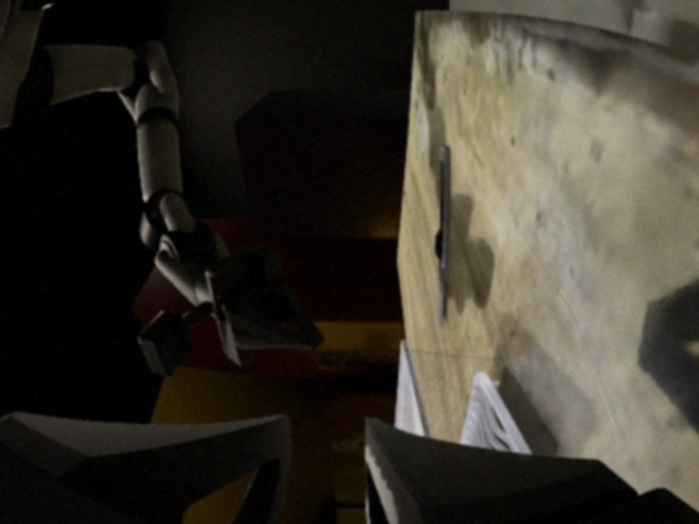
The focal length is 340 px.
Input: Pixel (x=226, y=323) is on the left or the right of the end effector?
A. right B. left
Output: B
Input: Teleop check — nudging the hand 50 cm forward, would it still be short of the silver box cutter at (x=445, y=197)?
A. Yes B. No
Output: B
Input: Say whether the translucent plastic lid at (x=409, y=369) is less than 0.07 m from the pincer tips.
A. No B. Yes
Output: A
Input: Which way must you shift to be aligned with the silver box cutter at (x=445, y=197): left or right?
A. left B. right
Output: B
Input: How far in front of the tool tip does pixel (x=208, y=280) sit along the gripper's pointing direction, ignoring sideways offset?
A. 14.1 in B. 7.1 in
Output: B
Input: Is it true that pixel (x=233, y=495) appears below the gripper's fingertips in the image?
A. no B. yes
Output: B
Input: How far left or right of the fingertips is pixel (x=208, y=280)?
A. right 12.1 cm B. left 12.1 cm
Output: B
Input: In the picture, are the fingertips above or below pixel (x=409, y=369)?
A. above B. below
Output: B
